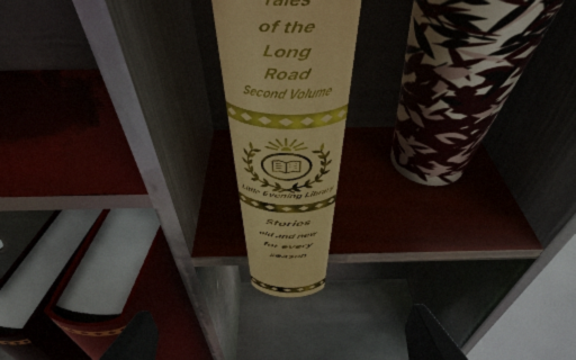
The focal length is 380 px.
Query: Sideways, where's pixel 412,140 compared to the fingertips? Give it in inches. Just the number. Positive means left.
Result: -3.7
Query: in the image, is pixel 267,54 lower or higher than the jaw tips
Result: higher
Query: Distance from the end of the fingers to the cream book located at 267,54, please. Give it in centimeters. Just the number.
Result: 8.3
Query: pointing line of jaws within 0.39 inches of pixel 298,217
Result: no
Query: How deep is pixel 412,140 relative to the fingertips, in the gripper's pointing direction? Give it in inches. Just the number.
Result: 6.8
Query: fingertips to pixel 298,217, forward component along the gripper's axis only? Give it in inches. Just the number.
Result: 2.6
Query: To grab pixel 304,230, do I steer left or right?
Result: right
